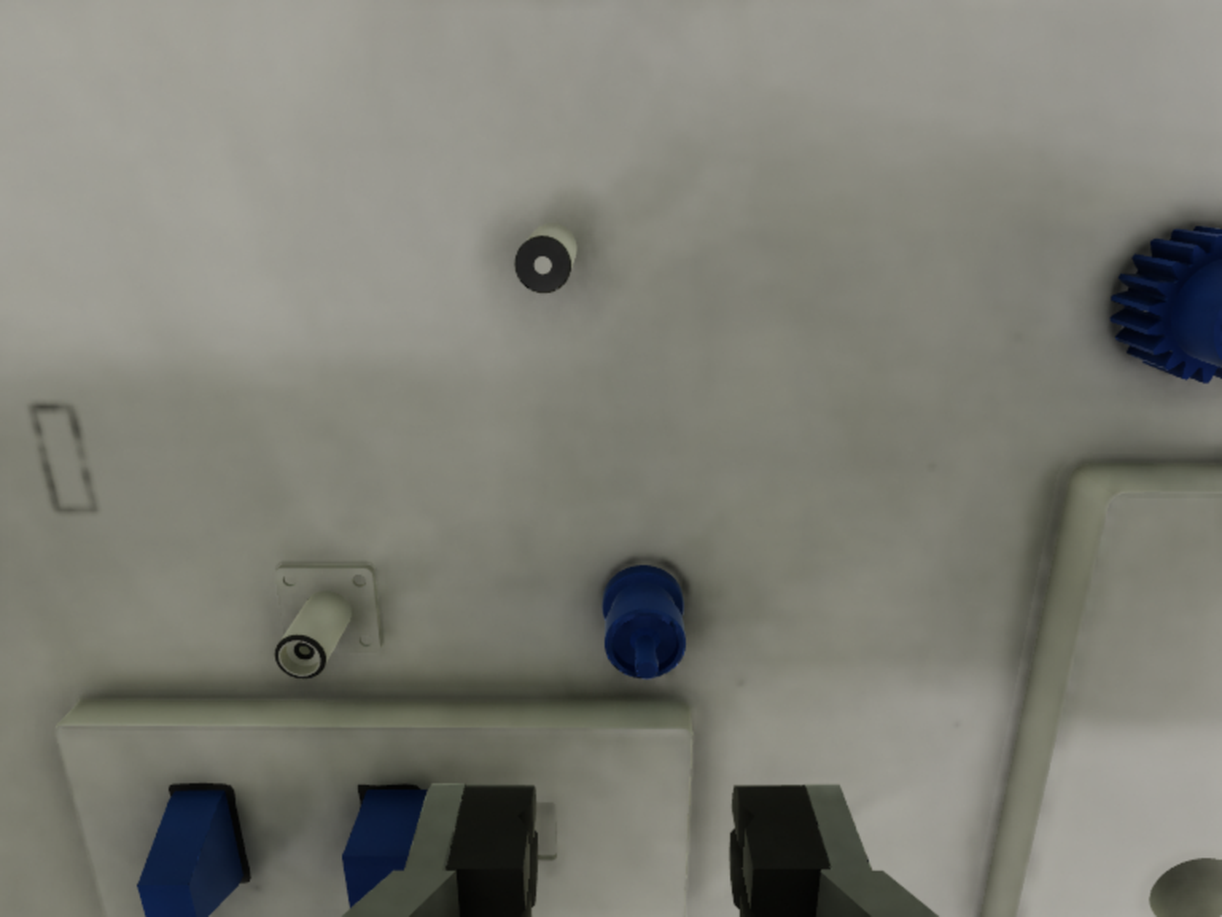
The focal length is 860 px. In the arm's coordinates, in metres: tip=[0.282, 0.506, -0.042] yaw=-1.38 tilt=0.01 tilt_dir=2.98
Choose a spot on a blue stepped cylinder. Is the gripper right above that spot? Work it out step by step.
Blue stepped cylinder: at (657, 615)
Spot straight below the gripper: (629, 663)
Offset right in the image ~ 0.004 m
Offset up in the image ~ 0.020 m
Image right, in the arm's axes = (cos(yaw), sin(yaw)) = (cos(-1.38), sin(-1.38)) = (0.190, -0.982)
Image up, in the arm's axes = (-sin(yaw), cos(yaw)) = (0.982, 0.190)
Move = offset right * image right + offset up * image up = 0.004 * (0.190, -0.982) + 0.020 * (0.982, 0.190) = (0.020, 0.000) m
Goal = tip + move = (0.282, 0.506) + (0.020, 0.000) = (0.302, 0.506) m
Length of the move = sqrt(0.020**2 + 0.000**2) = 0.02000 m
Lined up (within 0.02 m)? 0.02000 >= 0.02, so no
